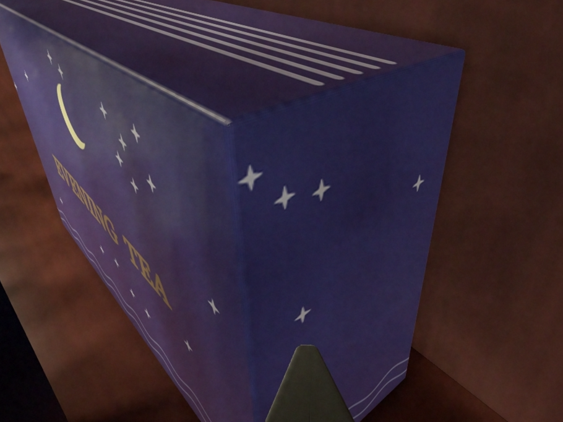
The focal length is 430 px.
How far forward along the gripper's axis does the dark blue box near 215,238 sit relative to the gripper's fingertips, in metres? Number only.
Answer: 0.055
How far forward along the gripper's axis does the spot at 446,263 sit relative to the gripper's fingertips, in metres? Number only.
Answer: 0.156
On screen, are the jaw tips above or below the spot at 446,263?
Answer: below
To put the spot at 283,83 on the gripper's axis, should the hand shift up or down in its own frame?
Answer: up
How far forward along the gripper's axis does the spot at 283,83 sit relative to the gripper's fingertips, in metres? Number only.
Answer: 0.072
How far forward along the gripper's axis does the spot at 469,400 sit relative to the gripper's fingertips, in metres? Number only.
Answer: 0.134
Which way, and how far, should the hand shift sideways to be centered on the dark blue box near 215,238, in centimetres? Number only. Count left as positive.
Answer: 3.2
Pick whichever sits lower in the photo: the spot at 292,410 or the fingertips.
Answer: the spot at 292,410
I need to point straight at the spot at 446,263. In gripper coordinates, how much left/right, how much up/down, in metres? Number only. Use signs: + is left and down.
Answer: -0.092, 0.074
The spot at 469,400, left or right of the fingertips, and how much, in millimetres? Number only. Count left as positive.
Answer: -113
